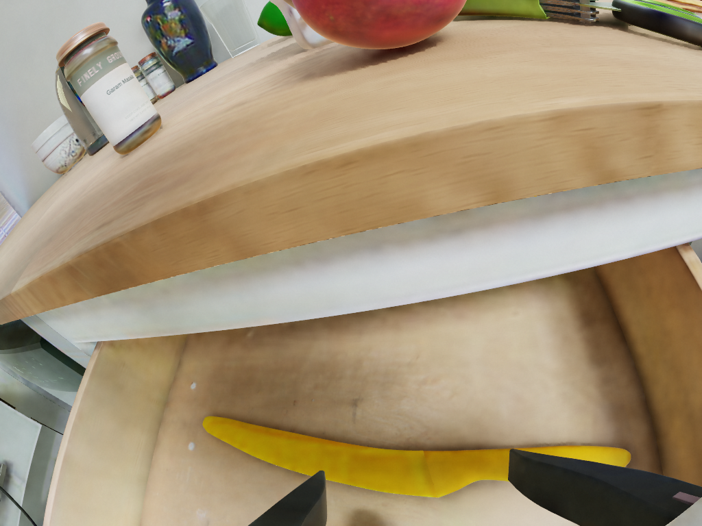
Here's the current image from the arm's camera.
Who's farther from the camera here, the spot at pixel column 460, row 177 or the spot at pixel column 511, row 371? The spot at pixel column 511, row 371.
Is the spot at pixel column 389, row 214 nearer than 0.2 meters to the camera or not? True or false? True.
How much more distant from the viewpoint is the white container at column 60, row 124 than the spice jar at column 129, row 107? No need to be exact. 0.39 meters.
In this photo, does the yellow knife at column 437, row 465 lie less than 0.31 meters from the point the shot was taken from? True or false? True.
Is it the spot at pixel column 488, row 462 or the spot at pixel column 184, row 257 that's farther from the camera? The spot at pixel column 488, row 462.
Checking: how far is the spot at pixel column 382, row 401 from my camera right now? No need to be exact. 0.23 meters.
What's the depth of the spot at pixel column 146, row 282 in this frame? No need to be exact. 0.11 meters.
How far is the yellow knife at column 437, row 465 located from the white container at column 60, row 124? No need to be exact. 1.05 meters.
